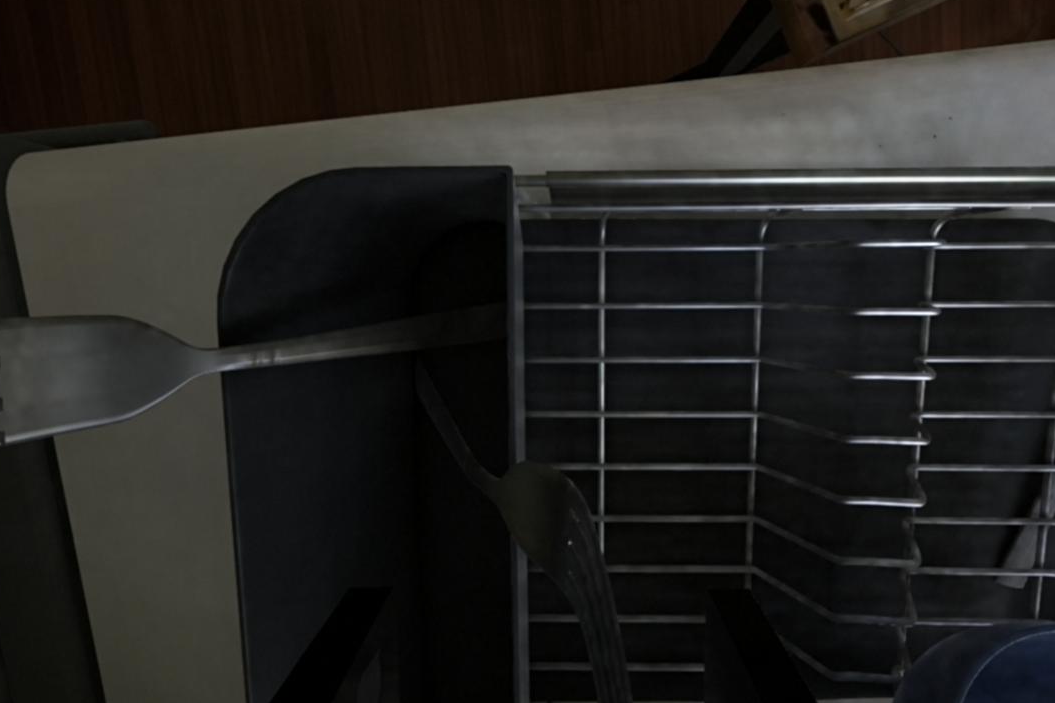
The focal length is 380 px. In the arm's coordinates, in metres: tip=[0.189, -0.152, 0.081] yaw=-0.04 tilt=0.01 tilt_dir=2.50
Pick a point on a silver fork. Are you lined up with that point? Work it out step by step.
Silver fork: at (68, 361)
Spot straight below the gripper: (552, 520)
Gap right in the picture ≈ -0.106 m
Gap up in the picture ≈ 0.040 m
Picture right, in the arm's axes = (cos(yaw), sin(yaw)) = (cos(-0.04), sin(-0.04)) = (0.999, -0.040)
Picture up, in the arm's axes = (-sin(yaw), cos(yaw)) = (0.040, 0.999)
Move = gap right × picture right + gap up × picture up = -0.106 × (0.999, -0.040) + 0.040 × (0.040, 0.999) = (-0.104, 0.044) m
Goal = tip + move = (0.189, -0.152) + (-0.104, 0.044) = (0.085, -0.108) m
Distance to move = √((-0.104)² + 0.044²) = 0.113 m
Lined up (within 0.02 m)? 0.113 ≥ 0.02, so no
